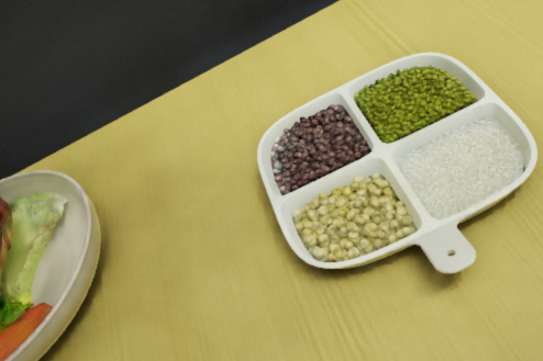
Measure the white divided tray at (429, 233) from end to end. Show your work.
Physical size ≈ 16.5 cm
Edges: (284, 236), (519, 119)
Size in the image = √((519 - 284)² + (236 - 119)²) = 263 px
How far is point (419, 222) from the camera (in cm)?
31.9
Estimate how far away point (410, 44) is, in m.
0.45
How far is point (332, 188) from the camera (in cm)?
36.6
